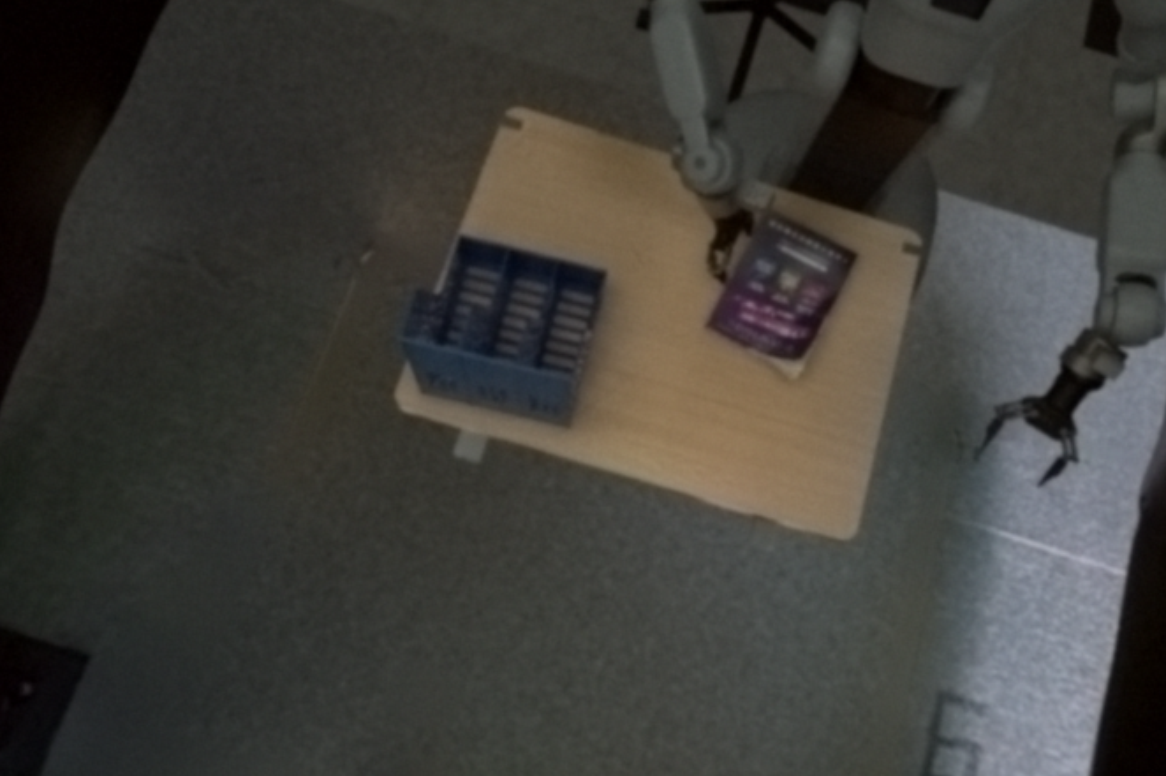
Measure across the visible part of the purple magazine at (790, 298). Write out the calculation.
True size: about 18.5 cm
Endpoints: (734, 269), (827, 318)
Size in the image = sqrt((827 - 734)^2 + (318 - 269)^2) = 105 px
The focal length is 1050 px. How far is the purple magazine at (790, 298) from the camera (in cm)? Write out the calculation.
Depth = focal length * true size / size in the image = 1050 * 18.5 / 105 = 185.0 cm
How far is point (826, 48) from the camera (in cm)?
157.8
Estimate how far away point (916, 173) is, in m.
2.330
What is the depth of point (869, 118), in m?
1.686
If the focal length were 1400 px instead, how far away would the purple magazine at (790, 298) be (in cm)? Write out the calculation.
Depth = focal length * true size / size in the image = 1400 * 18.5 / 105 = 246.7 cm
